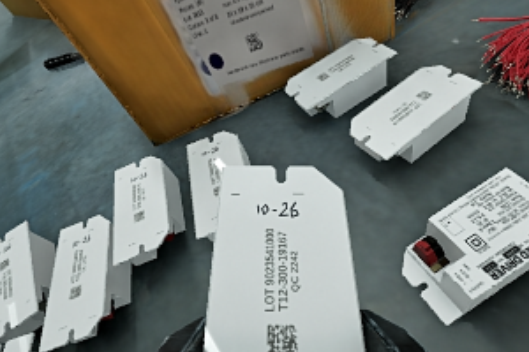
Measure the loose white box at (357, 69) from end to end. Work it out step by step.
Physical size ≈ 8.4 cm
Opposite edges: (299, 106), (392, 49)
Apparent size = √((392 - 299)² + (106 - 49)²) = 109 px
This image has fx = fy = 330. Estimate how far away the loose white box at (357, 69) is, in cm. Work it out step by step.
Depth = focal length · physical size / apparent size = 330 · 8.4 / 109 = 25.4 cm
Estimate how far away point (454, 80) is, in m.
0.216
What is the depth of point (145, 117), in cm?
27.7
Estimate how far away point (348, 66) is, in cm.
25.3
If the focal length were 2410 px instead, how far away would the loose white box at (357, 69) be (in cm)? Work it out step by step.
Depth = focal length · physical size / apparent size = 2410 · 8.4 / 109 = 185.7 cm
